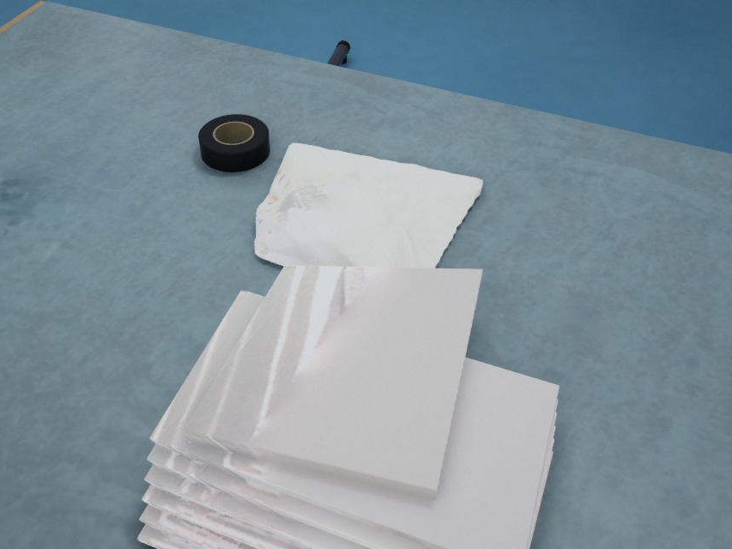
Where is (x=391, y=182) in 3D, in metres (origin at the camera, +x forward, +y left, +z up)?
(0.674, -0.021, 0.074)

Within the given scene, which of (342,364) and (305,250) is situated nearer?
(342,364)

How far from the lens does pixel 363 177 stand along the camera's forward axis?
0.675m

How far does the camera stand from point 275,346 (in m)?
0.480

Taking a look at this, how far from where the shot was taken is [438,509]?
1.366 feet

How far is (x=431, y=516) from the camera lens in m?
0.414

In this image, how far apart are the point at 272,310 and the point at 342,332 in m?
0.046

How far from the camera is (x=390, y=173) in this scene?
26.84 inches

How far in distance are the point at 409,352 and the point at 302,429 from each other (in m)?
0.080

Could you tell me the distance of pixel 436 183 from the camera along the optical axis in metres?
0.682

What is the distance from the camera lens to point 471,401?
466 mm

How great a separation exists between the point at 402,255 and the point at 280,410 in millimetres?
204

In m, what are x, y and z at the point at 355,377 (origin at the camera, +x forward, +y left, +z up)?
(0.465, 0.006, -0.057)

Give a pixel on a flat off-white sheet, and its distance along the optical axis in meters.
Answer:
(312, 226), 0.617 meters

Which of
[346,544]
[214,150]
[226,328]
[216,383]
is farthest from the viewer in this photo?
[214,150]

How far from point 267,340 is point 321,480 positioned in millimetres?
94

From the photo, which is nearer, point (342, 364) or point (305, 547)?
point (305, 547)

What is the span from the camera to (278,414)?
44.5cm
